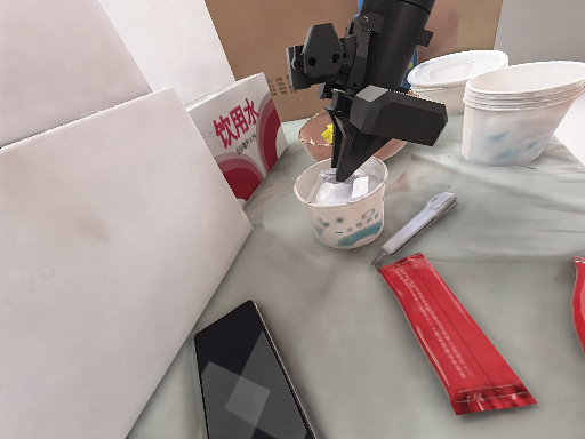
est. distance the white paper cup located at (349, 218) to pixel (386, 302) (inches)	3.6
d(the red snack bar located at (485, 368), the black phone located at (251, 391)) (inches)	6.8
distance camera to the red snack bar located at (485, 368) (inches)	6.1
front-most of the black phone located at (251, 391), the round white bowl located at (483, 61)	black phone
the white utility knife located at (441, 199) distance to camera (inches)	11.3
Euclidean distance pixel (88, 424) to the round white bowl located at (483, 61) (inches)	33.9
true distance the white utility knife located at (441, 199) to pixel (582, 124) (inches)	62.6
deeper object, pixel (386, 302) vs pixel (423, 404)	pixel (386, 302)
